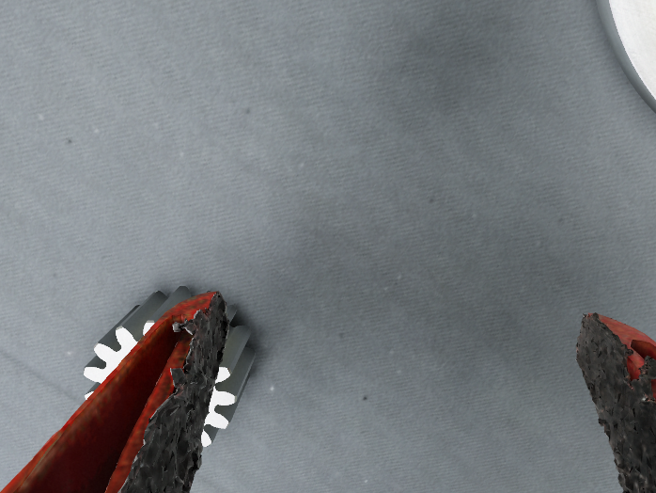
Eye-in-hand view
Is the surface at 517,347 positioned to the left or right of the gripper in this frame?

right

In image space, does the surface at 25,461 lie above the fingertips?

no

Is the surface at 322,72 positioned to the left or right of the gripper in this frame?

left

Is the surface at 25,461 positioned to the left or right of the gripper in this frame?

left

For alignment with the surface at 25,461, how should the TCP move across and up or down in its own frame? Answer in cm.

left 12.5 cm and down 9.0 cm

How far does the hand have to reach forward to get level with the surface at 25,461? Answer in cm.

4.1 cm

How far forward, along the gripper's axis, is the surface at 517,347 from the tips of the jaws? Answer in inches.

2.0 in

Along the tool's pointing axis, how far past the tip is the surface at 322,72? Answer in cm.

6.6 cm

